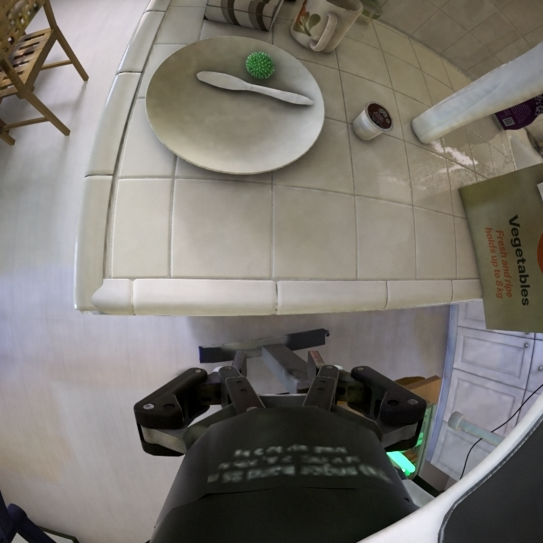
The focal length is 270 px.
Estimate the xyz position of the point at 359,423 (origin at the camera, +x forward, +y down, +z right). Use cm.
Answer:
(6.9, 4.7, 2.7)

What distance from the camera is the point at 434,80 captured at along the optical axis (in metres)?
0.400

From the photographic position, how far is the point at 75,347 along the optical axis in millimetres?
1001

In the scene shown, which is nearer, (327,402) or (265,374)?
(327,402)

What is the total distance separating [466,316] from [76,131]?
262.4cm

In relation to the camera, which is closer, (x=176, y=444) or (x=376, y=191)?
(x=176, y=444)

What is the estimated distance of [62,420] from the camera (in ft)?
3.110

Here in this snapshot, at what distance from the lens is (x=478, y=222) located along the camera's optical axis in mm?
374

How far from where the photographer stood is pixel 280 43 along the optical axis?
0.994 ft

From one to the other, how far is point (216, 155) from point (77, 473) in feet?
6.024

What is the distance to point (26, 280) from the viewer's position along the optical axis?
0.930 meters

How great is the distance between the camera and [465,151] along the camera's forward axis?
0.410 metres

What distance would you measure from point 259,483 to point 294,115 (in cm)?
34.7

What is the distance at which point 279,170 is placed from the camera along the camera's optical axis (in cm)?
29.8

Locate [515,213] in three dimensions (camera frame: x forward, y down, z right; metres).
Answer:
(0.298, -0.095, 0.400)

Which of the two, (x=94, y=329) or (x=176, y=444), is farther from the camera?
(x=94, y=329)

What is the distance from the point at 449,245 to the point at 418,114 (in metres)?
0.243
